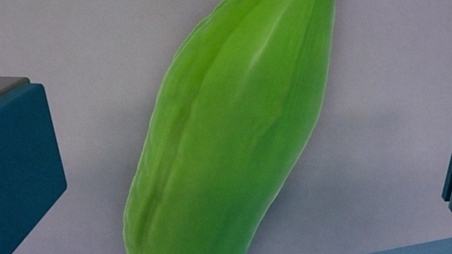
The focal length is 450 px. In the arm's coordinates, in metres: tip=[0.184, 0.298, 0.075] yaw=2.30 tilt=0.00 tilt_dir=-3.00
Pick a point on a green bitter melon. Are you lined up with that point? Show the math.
Green bitter melon: at (206, 152)
Where the gripper would land: (260, 83)
Error right in the image ≈ -0.014 m
Error up in the image ≈ -0.019 m
Image right, in the arm's axes = (cos(yaw), sin(yaw)) = (cos(2.30), sin(2.30)) = (-0.666, 0.746)
Image up, in the arm's axes = (-sin(yaw), cos(yaw)) = (-0.746, -0.666)
Move = error right × image right + error up × image up = -0.014 × (-0.666, 0.746) + (-0.019) × (-0.746, -0.666) = (0.023, 0.002) m
New position = tip + move = (0.184, 0.298) + (0.023, 0.002) = (0.207, 0.300) m
Length of the move = √(0.023² + 0.002²) = 0.023 m
Lined up (within 0.02 m)? 0.023 ≥ 0.02, so no
